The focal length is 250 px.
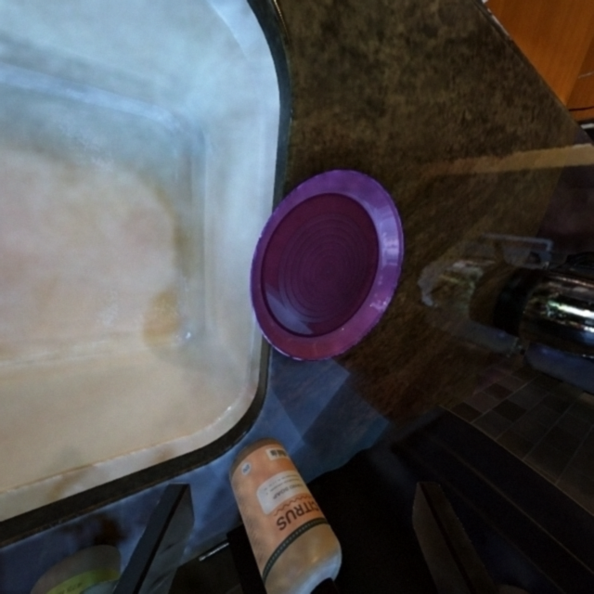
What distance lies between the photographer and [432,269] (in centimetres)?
36.4

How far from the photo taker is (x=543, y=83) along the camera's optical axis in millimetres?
361

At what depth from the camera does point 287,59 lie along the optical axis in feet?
0.590

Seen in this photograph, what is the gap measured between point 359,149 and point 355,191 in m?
0.038

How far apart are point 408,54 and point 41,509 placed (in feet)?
1.677

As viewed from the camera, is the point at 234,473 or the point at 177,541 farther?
the point at 234,473

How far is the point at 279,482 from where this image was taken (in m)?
0.237

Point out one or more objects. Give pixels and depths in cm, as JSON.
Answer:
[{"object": "purple plate", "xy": [327, 261], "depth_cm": 25.2}, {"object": "dark glossy container", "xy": [534, 311], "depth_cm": 48.5}, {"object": "soap bottle", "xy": [303, 533], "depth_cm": 20.1}]

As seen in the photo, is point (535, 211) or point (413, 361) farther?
point (535, 211)

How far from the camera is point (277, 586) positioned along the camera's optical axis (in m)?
0.183

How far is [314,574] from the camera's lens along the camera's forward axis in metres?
0.184

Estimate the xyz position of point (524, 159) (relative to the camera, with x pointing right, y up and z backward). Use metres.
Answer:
(0.373, 0.225, -0.403)

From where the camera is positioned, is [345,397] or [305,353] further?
[345,397]

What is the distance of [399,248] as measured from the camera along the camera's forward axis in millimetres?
280

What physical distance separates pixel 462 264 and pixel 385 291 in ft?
0.666

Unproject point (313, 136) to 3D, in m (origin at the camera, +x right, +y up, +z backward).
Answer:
(0.014, 0.134, -0.206)

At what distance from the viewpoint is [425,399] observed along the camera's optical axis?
1.657 feet

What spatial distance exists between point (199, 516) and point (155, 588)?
0.269 meters
